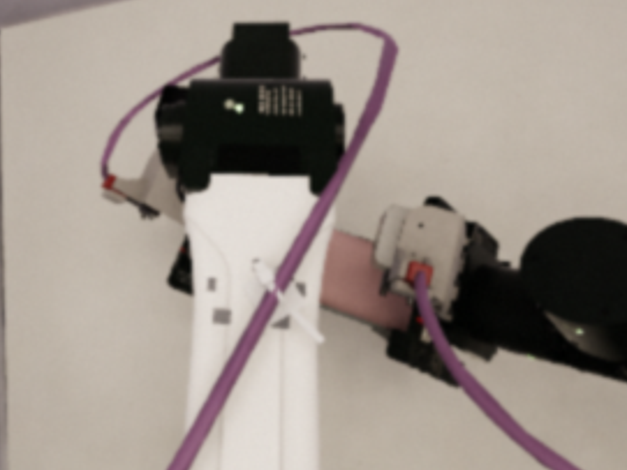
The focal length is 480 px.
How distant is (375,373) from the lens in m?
0.606

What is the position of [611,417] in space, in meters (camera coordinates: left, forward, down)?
(-0.284, 0.635, 0.179)

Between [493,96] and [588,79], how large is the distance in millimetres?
116

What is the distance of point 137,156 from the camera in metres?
0.606

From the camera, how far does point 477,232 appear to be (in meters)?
0.442

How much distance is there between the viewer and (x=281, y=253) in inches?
7.45

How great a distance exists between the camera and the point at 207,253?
0.187 meters

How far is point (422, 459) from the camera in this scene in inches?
23.54

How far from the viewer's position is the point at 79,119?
1.975 feet

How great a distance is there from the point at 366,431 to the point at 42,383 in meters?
0.377

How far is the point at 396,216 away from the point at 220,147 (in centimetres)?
17.2

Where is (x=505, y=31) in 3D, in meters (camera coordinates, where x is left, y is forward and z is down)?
(-0.238, 0.709, -0.279)

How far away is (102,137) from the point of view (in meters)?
0.603

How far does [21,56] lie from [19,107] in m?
0.085

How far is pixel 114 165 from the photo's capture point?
1.965ft

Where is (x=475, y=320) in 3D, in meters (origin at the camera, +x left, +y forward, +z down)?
(-0.099, 0.384, 0.054)
